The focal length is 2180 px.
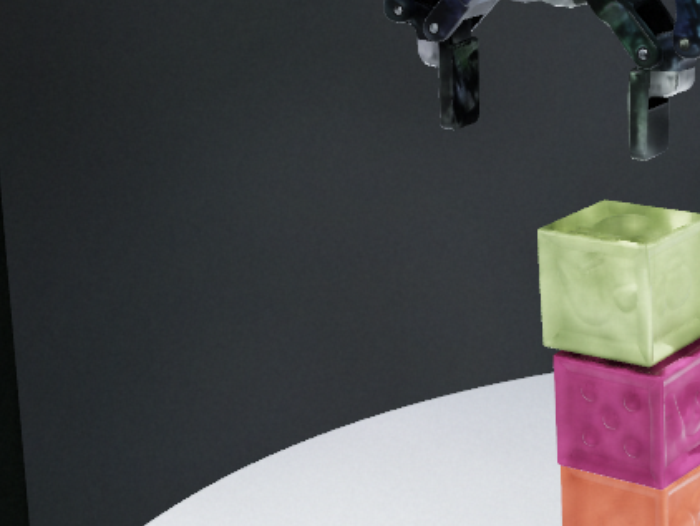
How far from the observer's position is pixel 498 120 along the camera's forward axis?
1859 mm

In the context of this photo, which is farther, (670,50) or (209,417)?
(209,417)

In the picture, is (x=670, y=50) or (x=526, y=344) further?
(x=526, y=344)

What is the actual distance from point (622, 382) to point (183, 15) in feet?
3.748

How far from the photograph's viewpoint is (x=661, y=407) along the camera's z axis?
0.914 m

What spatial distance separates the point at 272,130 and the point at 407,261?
0.174 metres

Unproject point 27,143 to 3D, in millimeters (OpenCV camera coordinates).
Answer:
(-319, -118, 2143)

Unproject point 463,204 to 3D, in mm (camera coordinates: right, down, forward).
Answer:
(99, -51, 1901)

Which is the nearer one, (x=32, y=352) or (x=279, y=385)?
(x=279, y=385)

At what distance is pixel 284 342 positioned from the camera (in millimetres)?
2046

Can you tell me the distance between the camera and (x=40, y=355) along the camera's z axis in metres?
2.214

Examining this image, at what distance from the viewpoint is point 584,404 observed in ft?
3.095

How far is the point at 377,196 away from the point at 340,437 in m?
0.548

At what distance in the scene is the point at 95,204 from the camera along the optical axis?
211.9 centimetres

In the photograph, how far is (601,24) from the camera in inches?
70.20

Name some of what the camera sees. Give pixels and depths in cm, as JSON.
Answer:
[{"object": "yellow-green cube", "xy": [649, 282], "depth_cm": 90.7}, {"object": "orange cube", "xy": [617, 525], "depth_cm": 95.6}]

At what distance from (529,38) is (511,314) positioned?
248 millimetres

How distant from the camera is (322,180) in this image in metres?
1.971
